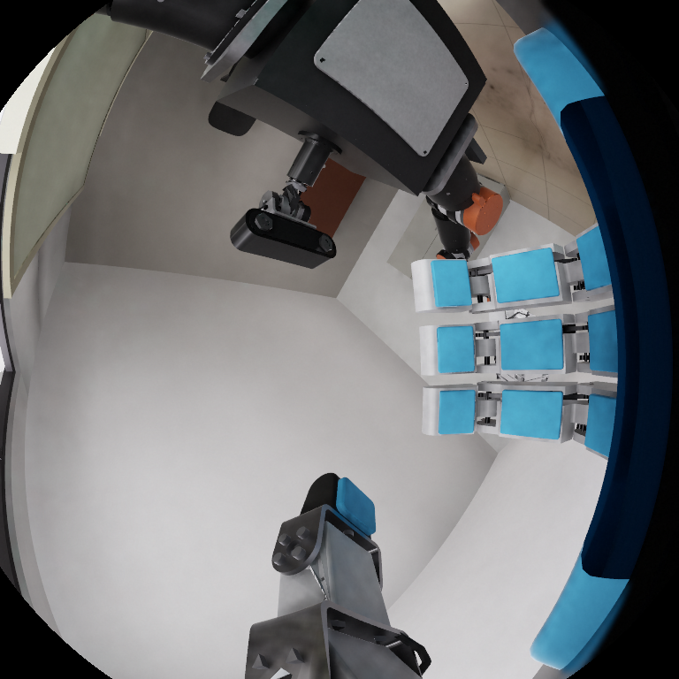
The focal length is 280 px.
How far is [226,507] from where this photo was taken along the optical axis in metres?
1.215

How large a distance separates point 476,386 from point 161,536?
4.805 feet

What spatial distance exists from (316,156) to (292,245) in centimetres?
13.5

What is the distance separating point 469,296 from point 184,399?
192.7 cm

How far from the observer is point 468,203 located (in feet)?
1.780

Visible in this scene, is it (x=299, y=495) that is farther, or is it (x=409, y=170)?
(x=299, y=495)

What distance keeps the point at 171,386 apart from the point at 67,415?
0.768 m

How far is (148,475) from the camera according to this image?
1100 millimetres

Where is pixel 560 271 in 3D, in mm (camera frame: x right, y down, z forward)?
(98, -30, 95)

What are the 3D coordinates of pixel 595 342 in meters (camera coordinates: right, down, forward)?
(0.098, 0.001, 0.076)

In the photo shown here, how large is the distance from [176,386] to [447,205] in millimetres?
1885

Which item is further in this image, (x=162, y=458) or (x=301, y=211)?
(x=162, y=458)

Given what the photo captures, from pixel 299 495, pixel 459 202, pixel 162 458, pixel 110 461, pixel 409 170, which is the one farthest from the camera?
pixel 299 495

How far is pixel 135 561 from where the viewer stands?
71.1cm

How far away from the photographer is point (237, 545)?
3.483 ft

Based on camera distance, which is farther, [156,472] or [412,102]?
[156,472]

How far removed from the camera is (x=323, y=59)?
185 mm

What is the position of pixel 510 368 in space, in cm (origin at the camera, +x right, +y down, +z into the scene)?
(8.0, 1.3, 11.4)

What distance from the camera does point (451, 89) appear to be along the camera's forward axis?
0.277 meters

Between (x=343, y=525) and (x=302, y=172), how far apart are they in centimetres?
39.8

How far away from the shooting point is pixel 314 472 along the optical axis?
1.716 meters

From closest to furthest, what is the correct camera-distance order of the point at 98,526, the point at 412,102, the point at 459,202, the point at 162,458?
the point at 412,102 → the point at 459,202 → the point at 98,526 → the point at 162,458

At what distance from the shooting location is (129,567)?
26.45 inches
